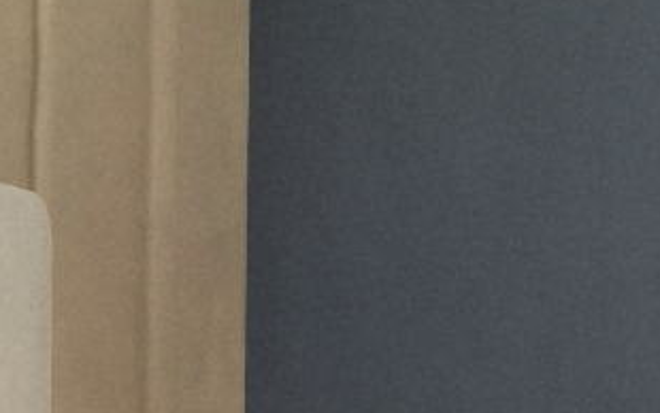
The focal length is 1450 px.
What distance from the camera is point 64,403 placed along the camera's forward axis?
1.98 metres

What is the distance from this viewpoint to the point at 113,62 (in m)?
2.03

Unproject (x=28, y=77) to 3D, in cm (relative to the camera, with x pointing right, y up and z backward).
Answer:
(-40.4, 17.2, -195.5)

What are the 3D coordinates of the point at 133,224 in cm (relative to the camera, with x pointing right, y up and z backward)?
(-27.6, -2.6, -203.3)

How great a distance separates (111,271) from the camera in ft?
6.61

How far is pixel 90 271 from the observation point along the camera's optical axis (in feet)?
6.56

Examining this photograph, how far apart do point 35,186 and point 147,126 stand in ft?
0.61

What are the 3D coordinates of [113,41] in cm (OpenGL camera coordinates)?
(-30.1, 22.9, -202.7)

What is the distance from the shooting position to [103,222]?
2010mm

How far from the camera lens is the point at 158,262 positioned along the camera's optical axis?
205.4 centimetres

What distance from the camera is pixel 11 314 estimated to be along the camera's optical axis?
103.4cm

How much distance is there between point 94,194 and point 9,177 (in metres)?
0.13

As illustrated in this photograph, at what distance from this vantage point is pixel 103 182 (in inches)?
79.23

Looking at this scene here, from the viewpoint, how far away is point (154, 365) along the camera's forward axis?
2045 millimetres
